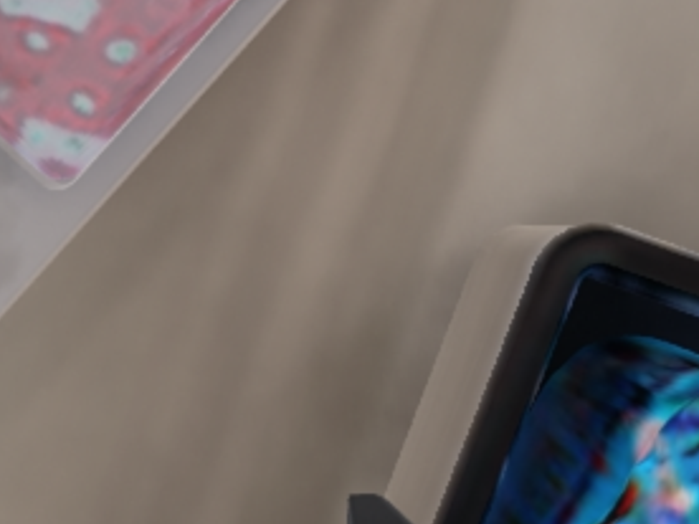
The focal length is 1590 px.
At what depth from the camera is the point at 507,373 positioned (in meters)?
0.193

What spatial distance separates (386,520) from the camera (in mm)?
121

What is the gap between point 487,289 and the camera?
0.780 ft

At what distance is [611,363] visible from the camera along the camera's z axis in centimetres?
24.8

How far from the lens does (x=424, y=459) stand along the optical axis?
23.6 centimetres

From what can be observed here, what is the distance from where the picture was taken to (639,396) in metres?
0.222

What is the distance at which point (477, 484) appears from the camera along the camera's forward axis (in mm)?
194
